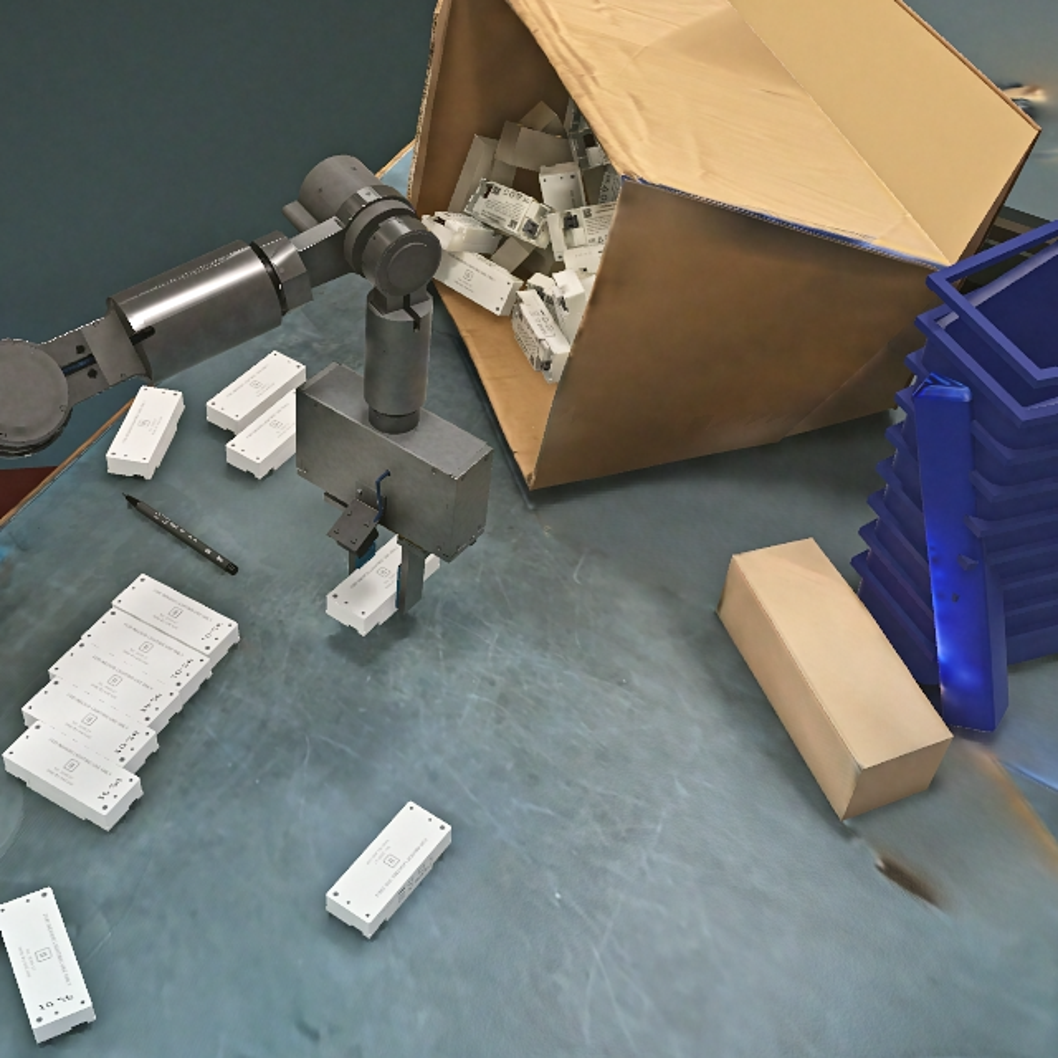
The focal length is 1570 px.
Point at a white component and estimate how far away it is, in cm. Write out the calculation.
Position in the image: (354, 609)
Edge pixels: (357, 569), (393, 611)
Apparent span = sqrt((393 - 357)^2 + (611 - 569)^2) = 55 px
True span ≈ 4.3 cm
Depth = focal length * true span / apparent span = 1570 * 4.3 / 55 = 122.7 cm
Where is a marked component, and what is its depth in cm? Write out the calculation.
Position in the image: (98, 777)
Edge pixels: (14, 742), (128, 808)
Apparent span = sqrt((128 - 14)^2 + (808 - 742)^2) = 132 px
True span ≈ 9.8 cm
Depth = focal length * true span / apparent span = 1570 * 9.8 / 132 = 116.6 cm
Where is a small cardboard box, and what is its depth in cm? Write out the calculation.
Position in the image: (876, 748)
Edge pixels: (760, 548), (907, 796)
Apparent span = sqrt((907 - 760)^2 + (796 - 548)^2) = 288 px
True span ≈ 22.2 cm
Depth = focal length * true span / apparent span = 1570 * 22.2 / 288 = 121.0 cm
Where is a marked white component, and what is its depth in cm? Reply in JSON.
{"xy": [199, 632], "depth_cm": 120.8}
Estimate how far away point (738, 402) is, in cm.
131.5
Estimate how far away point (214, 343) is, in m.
0.965
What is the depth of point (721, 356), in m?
1.251
